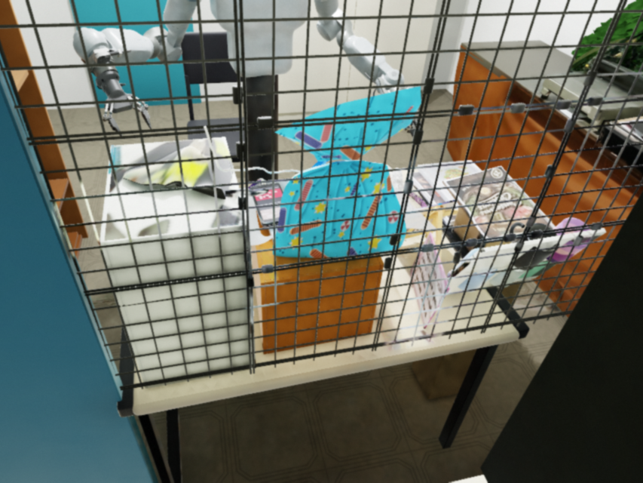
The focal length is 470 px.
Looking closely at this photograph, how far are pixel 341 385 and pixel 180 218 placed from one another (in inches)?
49.92

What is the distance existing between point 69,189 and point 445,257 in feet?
6.01

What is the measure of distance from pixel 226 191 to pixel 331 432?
117.7 cm

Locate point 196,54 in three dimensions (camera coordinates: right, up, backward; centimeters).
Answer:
(-62.2, 92.5, -232.1)

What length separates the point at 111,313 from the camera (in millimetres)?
2076

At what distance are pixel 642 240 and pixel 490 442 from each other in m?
1.08

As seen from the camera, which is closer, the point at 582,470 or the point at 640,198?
the point at 640,198

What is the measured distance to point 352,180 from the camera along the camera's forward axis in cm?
90.7

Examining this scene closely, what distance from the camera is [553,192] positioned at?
225.2cm

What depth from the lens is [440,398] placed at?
185.1 cm

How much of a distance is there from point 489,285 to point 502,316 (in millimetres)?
102

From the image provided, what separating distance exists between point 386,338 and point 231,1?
3.635 feet

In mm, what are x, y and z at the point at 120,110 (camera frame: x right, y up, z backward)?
(-597, 389, -1387)

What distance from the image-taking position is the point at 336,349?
111.3 centimetres

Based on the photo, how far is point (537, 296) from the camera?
2.33m

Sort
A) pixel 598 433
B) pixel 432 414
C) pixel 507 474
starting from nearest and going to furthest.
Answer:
1. pixel 598 433
2. pixel 507 474
3. pixel 432 414

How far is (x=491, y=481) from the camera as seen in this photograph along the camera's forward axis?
1.58 meters

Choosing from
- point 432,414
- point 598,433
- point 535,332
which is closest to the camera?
point 598,433

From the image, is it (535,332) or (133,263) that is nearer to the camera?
(133,263)

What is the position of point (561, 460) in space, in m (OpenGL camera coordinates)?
(0.619, -0.567, -1.234)

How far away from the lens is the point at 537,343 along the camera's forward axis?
2.10 meters

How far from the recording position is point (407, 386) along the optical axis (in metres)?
1.89

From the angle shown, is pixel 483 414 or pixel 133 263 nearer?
pixel 133 263
